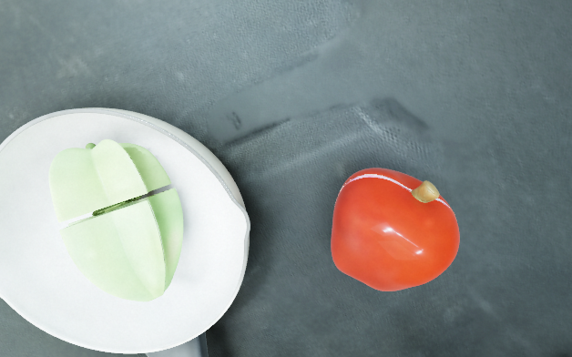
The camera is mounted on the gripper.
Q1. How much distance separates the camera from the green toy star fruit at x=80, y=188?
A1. around 11.5cm

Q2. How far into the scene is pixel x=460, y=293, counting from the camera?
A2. around 17.6cm

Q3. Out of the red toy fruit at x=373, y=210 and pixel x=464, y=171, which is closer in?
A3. the red toy fruit at x=373, y=210

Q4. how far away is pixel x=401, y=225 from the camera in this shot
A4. around 10.5cm

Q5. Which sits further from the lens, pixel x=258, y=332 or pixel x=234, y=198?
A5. pixel x=258, y=332

